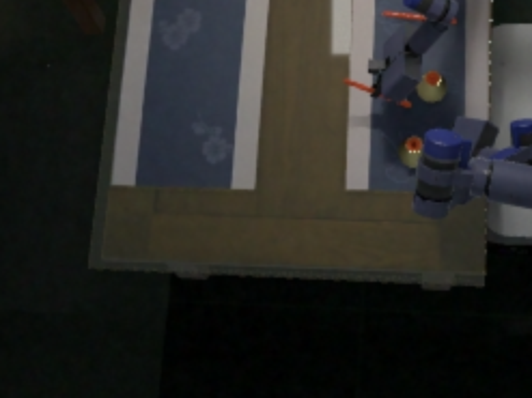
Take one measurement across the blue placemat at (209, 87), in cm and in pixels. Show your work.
Actual size ≈ 30.6 cm
Edges: (120, 81), (262, 91)
Size in pixels = sqrt((262 - 120)^2 + (91 - 81)^2) = 142 px
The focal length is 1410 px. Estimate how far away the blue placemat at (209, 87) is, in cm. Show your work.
Depth = focal length * actual size / size in pixels = 1410 * 30.6 / 142 = 303.8 cm
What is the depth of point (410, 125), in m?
3.045
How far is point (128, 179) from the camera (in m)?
2.976
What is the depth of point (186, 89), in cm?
304.3
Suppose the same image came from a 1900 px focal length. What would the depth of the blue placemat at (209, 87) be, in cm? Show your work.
Depth = focal length * actual size / size in pixels = 1900 * 30.6 / 142 = 409.4 cm
